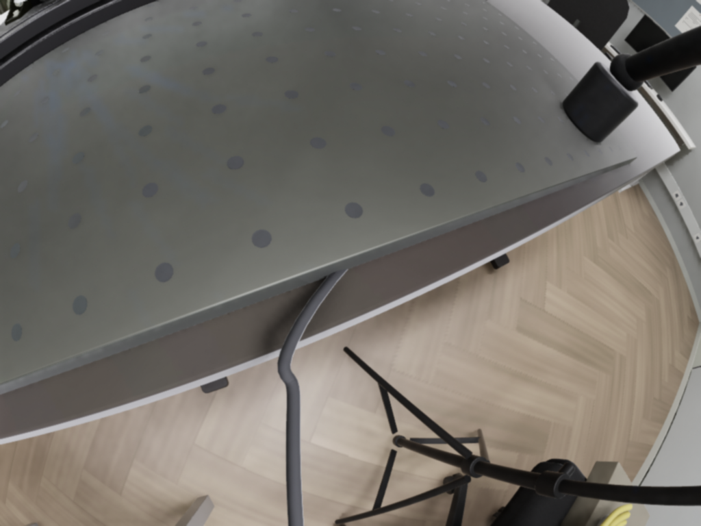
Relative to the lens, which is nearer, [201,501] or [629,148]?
[629,148]

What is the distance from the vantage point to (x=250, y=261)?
83 millimetres

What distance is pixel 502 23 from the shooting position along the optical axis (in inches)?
9.38

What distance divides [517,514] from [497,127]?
2.014 ft

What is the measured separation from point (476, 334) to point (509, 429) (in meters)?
0.364

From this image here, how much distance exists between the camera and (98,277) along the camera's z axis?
7.0 cm

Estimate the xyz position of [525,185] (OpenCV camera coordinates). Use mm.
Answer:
(80, -35, 124)

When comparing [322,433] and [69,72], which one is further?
[322,433]

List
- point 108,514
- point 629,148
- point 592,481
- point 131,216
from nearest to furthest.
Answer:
point 131,216
point 629,148
point 592,481
point 108,514

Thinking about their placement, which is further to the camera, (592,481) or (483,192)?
(592,481)

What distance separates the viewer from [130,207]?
3.16 inches

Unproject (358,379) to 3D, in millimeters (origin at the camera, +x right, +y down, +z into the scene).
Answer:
(22, 328, 834)

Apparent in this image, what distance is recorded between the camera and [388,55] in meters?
0.142

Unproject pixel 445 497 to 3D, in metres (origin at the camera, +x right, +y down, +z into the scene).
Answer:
(0.292, 0.717, 0.733)

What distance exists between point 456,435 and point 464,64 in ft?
3.174

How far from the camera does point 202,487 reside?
614mm

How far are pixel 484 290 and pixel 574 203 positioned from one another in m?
0.972

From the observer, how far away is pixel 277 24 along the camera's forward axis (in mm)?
136

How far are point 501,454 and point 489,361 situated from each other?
33.4 cm

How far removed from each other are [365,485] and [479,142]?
2.930 ft

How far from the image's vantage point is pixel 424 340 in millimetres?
924

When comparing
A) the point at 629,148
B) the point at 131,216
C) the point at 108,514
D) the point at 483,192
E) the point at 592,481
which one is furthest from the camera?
the point at 108,514

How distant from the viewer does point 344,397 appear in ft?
2.643
